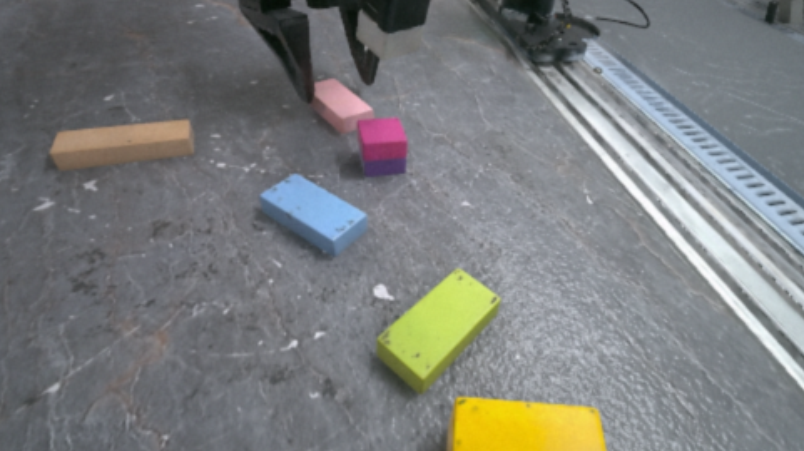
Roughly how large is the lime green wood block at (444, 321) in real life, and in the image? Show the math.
Actual span ≈ 6.2 cm
Opposite edges: (394, 371), (482, 284)
Apparent span = √((482 - 394)² + (371 - 284)²) = 124 px
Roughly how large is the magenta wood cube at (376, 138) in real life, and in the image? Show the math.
Actual span ≈ 3.2 cm
Opposite edges: (357, 141), (406, 136)
Apparent span = √((406 - 357)² + (141 - 136)²) = 49 px
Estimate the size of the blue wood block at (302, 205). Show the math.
Actual span ≈ 6.1 cm
Opposite edges: (273, 187), (355, 239)
Apparent span = √((355 - 273)² + (239 - 187)²) = 97 px
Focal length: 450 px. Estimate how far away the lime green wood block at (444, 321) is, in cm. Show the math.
Depth = focal length · actual span / apparent span = 450 · 6.2 / 124 = 22.5 cm
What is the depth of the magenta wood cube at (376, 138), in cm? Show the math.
Depth = focal length · actual span / apparent span = 450 · 3.2 / 49 = 29.4 cm
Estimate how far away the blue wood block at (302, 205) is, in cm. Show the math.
Depth = focal length · actual span / apparent span = 450 · 6.1 / 97 = 28.3 cm
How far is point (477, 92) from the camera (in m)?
0.435
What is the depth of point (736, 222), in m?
0.333
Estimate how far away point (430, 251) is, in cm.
27.4
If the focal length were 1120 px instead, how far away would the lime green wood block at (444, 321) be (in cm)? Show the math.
Depth = focal length · actual span / apparent span = 1120 · 6.2 / 124 = 56.0 cm
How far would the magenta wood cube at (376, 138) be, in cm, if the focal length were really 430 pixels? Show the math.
Depth = focal length · actual span / apparent span = 430 · 3.2 / 49 = 28.1 cm
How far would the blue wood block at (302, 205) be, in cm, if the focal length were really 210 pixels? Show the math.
Depth = focal length · actual span / apparent span = 210 · 6.1 / 97 = 13.2 cm
